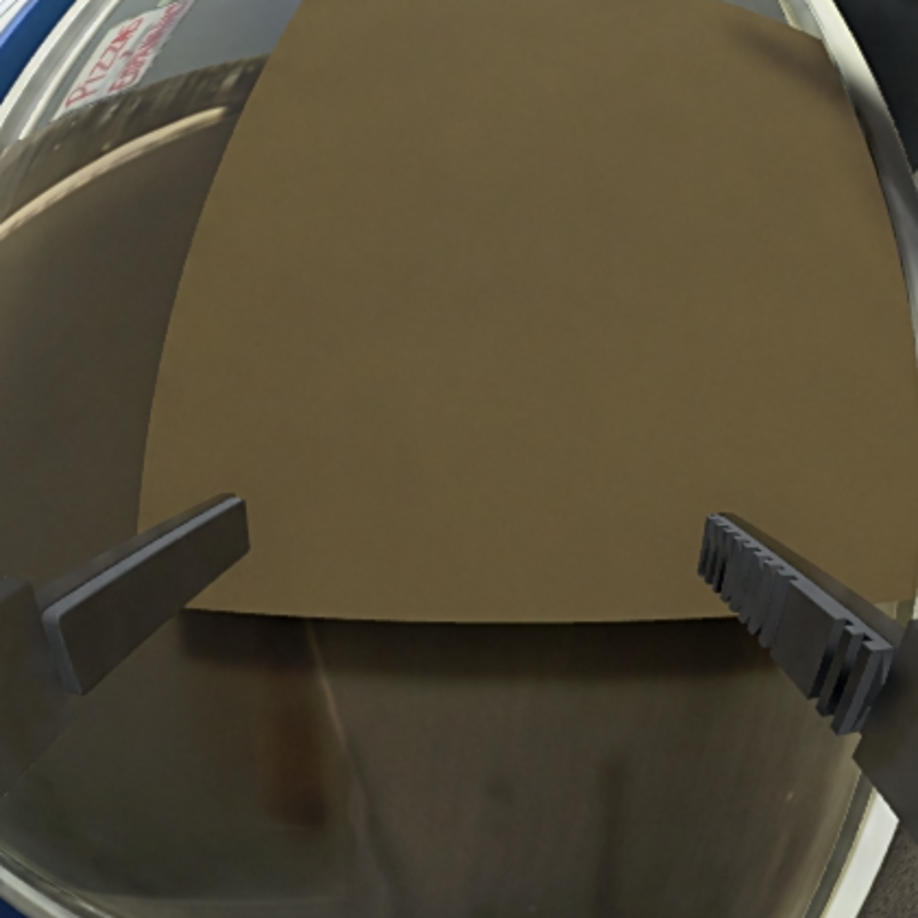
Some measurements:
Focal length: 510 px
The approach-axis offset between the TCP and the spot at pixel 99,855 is 0.9 in.
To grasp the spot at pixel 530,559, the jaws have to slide right.
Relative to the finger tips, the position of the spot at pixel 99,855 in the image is lower.
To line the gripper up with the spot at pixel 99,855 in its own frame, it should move 8.4 in left and 7.9 in down.
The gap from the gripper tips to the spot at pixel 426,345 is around 3.1 in.
